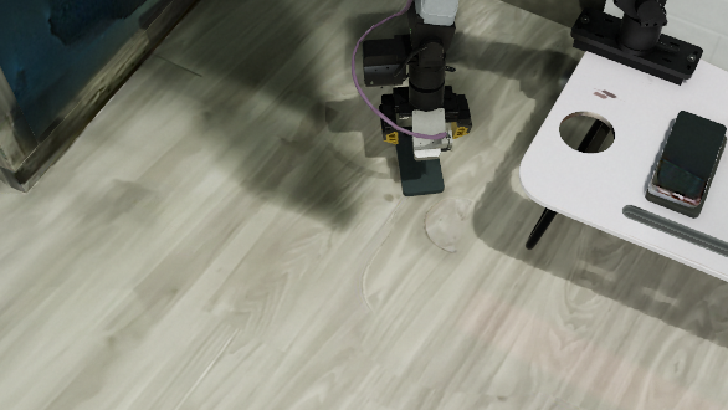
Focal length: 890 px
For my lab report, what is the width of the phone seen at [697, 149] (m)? 0.07
